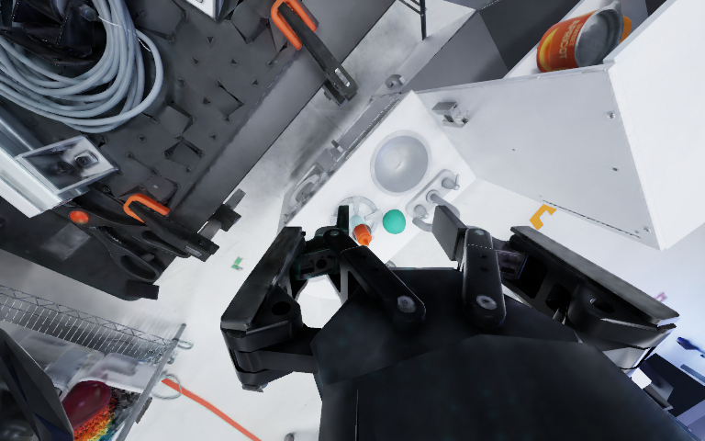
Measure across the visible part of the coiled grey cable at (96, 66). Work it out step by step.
True size ≈ 14.3 cm
Edges: (11, 100), (154, 44)
Size in the image = √((154 - 11)² + (100 - 44)²) = 154 px
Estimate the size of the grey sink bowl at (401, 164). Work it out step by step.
True size ≈ 16.2 cm
Edges: (385, 193), (415, 133)
Size in the image = √((415 - 385)² + (193 - 133)²) = 67 px
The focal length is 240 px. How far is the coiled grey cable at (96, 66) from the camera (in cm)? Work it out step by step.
Depth = focal length · true size / size in the image = 240 · 14.3 / 154 = 22.3 cm
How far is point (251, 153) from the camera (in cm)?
29.4
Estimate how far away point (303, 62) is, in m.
0.265
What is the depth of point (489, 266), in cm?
9.1
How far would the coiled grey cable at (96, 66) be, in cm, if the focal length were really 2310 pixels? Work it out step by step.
Depth = focal length · true size / size in the image = 2310 · 14.3 / 154 = 214.5 cm
